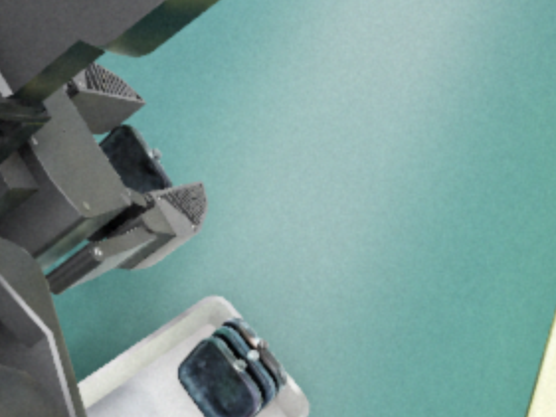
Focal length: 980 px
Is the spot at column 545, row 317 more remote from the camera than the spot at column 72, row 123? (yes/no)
yes

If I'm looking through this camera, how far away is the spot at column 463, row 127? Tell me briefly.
The spot at column 463, row 127 sits about 630 millimeters away.

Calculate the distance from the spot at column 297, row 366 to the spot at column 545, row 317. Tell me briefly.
About 153 millimeters apart.

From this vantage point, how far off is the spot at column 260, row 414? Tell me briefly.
It's about 514 millimeters away.

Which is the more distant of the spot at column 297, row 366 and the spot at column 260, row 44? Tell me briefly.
The spot at column 260, row 44 is more distant.

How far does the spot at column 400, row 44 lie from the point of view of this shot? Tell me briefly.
That's 652 millimeters.

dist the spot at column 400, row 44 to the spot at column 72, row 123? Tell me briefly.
347 millimeters

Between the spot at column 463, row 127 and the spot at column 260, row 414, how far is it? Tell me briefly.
Just about 235 millimeters.

